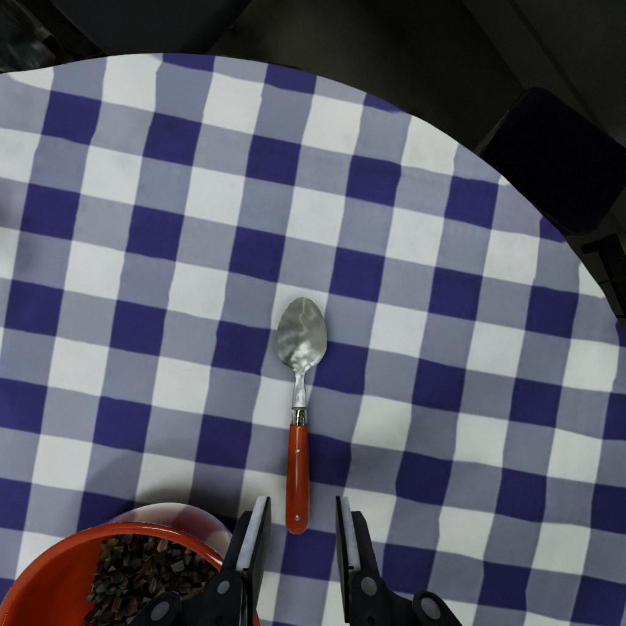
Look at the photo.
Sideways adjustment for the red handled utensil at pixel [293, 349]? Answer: Just about 1.1 cm to the left.
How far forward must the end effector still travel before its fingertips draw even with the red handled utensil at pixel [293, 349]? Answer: Approximately 7.2 cm.
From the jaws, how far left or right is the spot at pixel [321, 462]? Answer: 1.3 cm to the right or so.
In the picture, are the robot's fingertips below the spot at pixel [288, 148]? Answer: Yes.
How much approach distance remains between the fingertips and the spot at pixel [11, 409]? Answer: 7.0 cm in the pointing direction.
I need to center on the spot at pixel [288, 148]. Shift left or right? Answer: Left, I think.
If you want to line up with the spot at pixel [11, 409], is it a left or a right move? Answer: My answer: left.
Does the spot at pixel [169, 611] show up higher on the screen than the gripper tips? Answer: No.
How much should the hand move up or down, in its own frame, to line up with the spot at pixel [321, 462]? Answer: Shift 2.3 cm down.
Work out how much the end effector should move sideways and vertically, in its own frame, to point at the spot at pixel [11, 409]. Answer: You'd move 24.6 cm to the left and 2.4 cm up.
